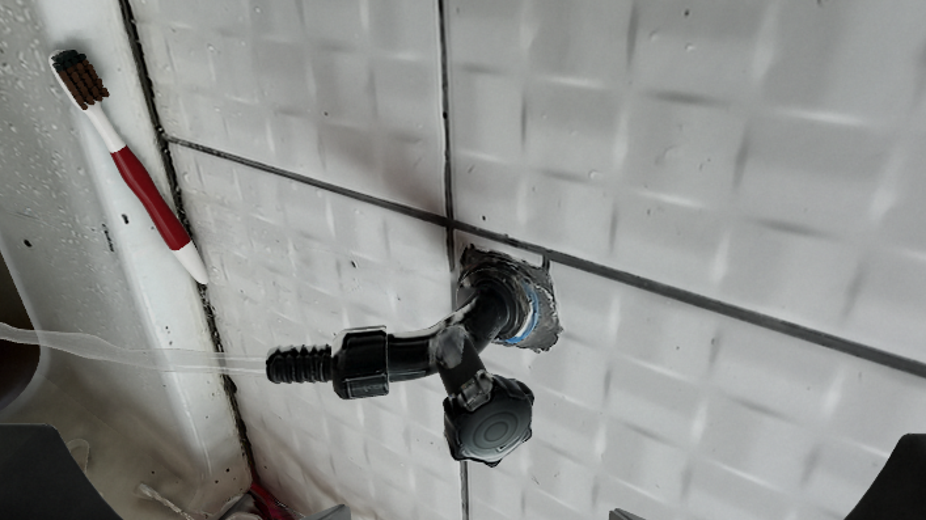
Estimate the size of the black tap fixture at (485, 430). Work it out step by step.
Actual span ≈ 3.1 cm
Edges: (483, 463), (490, 373)
Span in pixels = √((490 − 483)² + (463 − 373)²) = 90 px
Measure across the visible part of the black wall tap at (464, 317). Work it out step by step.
Actual span ≈ 9.5 cm
Edges: (332, 384), (548, 276)
Span in pixels = √((548 − 332)² + (384 − 276)²) = 241 px
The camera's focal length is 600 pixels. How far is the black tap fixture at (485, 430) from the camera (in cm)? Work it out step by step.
Depth = focal length × actual span / span in pixels = 600 × 3.1 / 90 = 20.7 cm
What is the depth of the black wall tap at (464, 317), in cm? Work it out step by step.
Depth = focal length × actual span / span in pixels = 600 × 9.5 / 241 = 23.7 cm
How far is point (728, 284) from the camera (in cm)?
20.2
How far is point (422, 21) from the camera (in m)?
0.230
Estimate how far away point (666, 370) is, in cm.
23.1
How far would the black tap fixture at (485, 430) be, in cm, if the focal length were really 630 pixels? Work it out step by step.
Depth = focal length × actual span / span in pixels = 630 × 3.1 / 90 = 21.7 cm
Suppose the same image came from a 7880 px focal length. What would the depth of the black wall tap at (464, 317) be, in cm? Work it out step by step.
Depth = focal length × actual span / span in pixels = 7880 × 9.5 / 241 = 310.6 cm
